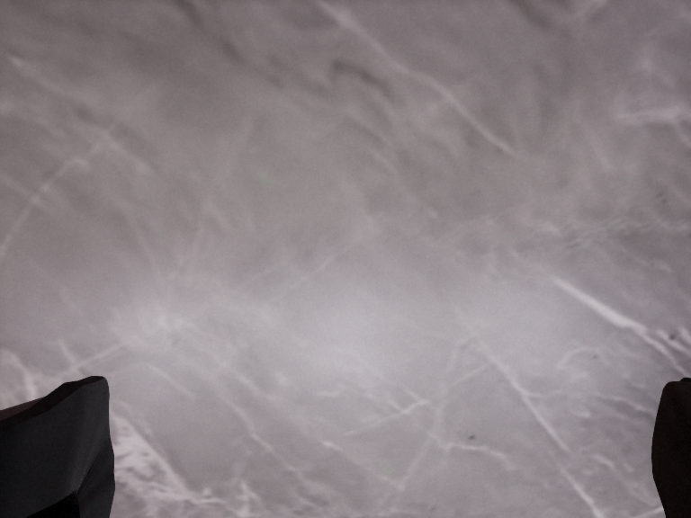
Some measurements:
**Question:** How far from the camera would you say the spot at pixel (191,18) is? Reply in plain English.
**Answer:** Its depth is about 15.8 cm.

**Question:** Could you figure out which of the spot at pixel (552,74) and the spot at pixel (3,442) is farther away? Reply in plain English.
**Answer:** The spot at pixel (552,74) is the more distant one.

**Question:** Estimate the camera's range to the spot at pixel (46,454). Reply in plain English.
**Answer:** It's about 8.5 cm away.

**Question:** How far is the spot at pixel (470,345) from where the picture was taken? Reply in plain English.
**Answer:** The spot at pixel (470,345) sits about 20.2 cm away.

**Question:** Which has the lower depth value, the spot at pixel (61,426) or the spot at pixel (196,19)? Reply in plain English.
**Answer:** I'd say the spot at pixel (61,426).

